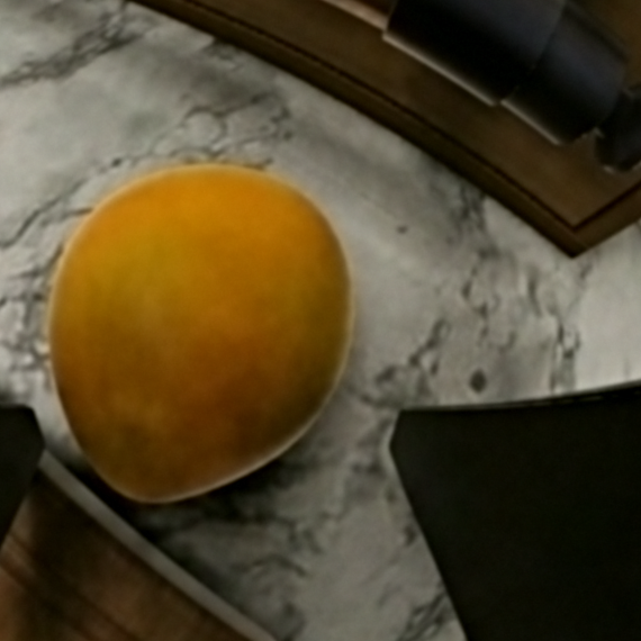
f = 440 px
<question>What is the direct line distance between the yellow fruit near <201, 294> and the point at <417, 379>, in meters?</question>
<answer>0.082 m</answer>
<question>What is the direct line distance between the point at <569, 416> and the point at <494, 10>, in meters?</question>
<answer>0.050 m</answer>
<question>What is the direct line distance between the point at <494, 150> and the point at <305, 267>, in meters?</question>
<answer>0.096 m</answer>
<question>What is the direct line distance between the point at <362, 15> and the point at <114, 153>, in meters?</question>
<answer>0.089 m</answer>
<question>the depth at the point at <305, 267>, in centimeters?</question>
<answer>7.0 cm</answer>
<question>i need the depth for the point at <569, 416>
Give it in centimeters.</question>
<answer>4.3 cm</answer>
